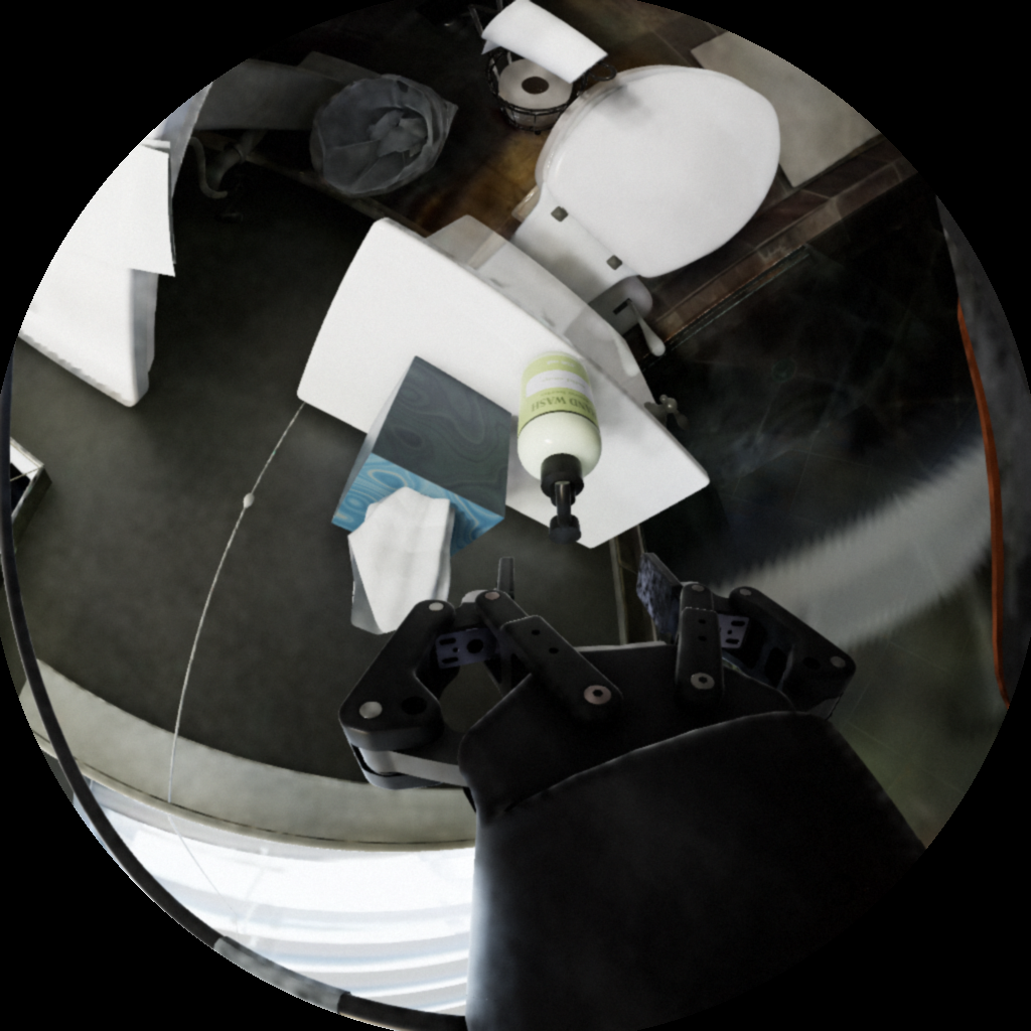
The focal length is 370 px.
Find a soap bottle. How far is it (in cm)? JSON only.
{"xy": [562, 455], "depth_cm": 23.8}
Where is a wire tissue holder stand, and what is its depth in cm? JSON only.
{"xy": [538, 110], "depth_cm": 30.8}
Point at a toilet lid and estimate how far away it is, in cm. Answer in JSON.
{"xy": [656, 171], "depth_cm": 36.1}
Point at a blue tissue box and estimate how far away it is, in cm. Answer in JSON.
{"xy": [416, 438], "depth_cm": 25.6}
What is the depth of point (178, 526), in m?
0.219
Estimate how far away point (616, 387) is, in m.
0.327
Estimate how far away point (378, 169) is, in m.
0.494
